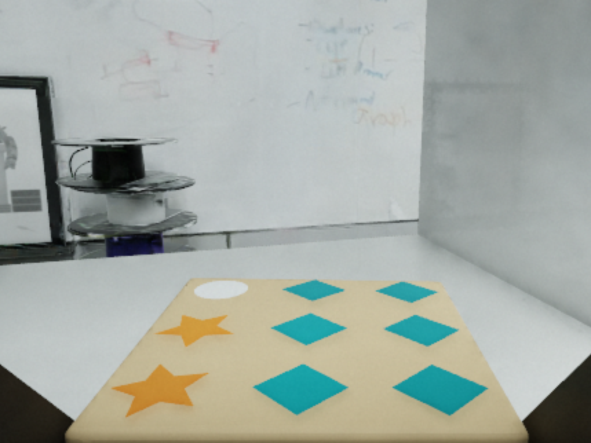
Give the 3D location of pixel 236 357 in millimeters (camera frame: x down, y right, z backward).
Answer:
(21, -9, -83)

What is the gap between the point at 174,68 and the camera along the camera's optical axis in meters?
1.088

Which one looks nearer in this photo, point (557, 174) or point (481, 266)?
point (557, 174)

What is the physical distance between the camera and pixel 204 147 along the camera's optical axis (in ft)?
3.720

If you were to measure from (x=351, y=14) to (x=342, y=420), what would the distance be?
117.4 cm

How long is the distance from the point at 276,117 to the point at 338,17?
0.250m

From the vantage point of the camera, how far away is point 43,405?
6.3 centimetres

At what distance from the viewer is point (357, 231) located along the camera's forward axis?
124.8 centimetres

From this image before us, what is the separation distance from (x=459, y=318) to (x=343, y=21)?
1.134 meters

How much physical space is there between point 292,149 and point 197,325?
1.093 metres

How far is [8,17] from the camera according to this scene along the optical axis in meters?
1.013

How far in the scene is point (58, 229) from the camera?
42.41 inches

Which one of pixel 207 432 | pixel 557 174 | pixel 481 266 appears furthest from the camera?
pixel 481 266

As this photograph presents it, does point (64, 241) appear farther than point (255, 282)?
Yes

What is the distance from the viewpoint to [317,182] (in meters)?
1.201

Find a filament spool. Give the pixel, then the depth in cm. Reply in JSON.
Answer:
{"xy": [121, 156], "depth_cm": 89.2}

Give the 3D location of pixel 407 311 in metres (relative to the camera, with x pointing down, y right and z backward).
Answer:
(0.017, 0.021, -0.099)

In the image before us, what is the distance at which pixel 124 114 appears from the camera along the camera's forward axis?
108.9 cm
